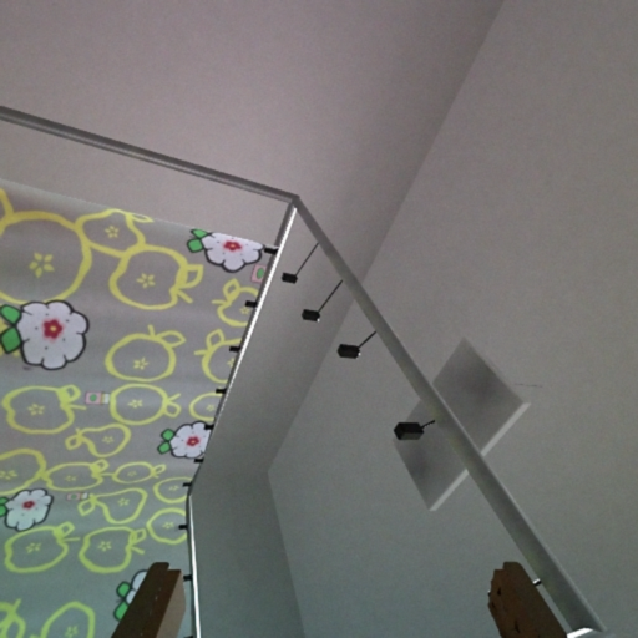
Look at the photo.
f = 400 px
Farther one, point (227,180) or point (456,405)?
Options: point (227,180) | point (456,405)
point (456,405)
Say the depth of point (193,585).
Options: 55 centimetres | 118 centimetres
118 centimetres
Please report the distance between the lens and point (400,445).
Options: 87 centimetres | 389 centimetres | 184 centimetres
184 centimetres
